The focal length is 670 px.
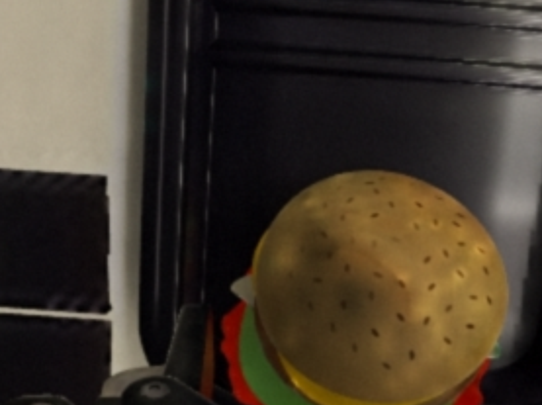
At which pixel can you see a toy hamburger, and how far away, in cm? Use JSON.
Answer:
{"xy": [374, 366], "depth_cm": 15.2}

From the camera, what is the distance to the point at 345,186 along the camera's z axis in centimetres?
17.6

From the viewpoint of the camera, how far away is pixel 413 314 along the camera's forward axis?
15.3 cm

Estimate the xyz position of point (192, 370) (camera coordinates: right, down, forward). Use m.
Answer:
(-0.015, 0.032, 0.124)

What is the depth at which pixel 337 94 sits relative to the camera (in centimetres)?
22.6

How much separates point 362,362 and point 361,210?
3.9 cm

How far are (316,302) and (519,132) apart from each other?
0.360ft

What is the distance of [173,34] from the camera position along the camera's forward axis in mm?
198

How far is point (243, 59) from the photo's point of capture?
226 mm

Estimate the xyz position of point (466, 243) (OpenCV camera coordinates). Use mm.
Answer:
(49, 11, 166)

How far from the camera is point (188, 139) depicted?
0.20 metres

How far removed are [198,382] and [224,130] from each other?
0.405 feet

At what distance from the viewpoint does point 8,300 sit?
24.2 cm

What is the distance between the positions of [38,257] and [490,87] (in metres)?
0.17

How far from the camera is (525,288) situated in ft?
0.76
